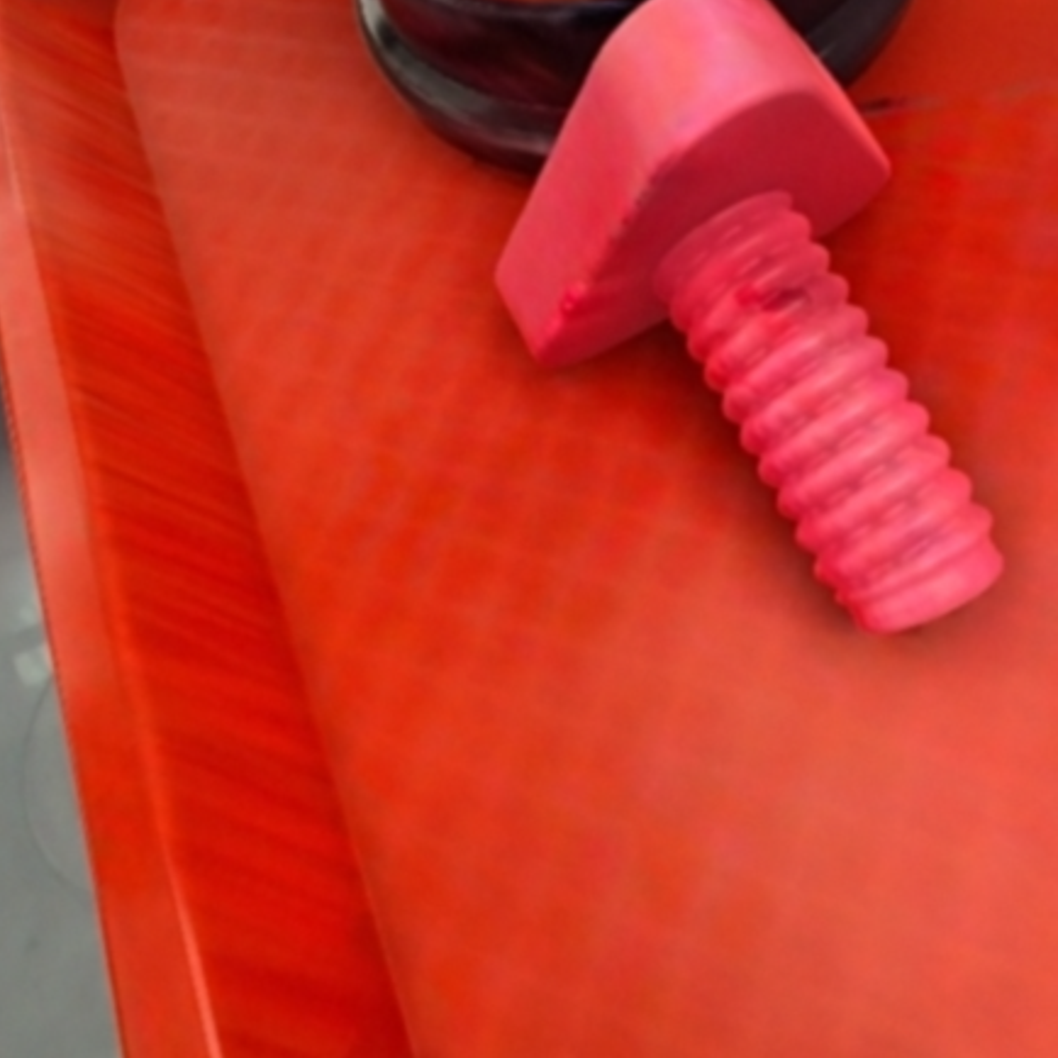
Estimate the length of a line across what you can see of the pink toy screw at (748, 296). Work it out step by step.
Physical span ≈ 5.7 cm
Edge pixels: (580, 91), (986, 587)
Span in the image = √((986 − 580)² + (587 − 91)²) = 641 px
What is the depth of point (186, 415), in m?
0.10
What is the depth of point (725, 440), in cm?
9.5
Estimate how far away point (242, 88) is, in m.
0.13
